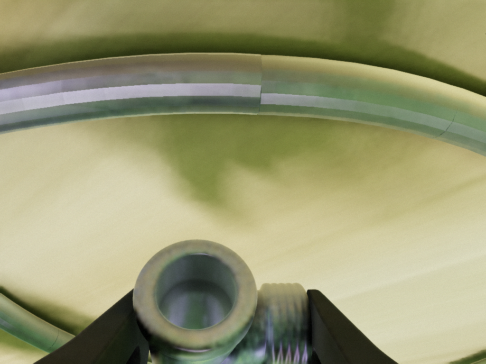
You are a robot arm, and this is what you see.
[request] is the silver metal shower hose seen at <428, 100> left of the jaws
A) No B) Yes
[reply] A) No
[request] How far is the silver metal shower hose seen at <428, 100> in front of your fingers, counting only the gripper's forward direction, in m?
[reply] 0.020 m
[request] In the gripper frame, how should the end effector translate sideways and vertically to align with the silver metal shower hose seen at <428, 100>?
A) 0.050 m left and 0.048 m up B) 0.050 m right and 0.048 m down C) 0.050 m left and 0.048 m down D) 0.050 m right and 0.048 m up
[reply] D) 0.050 m right and 0.048 m up
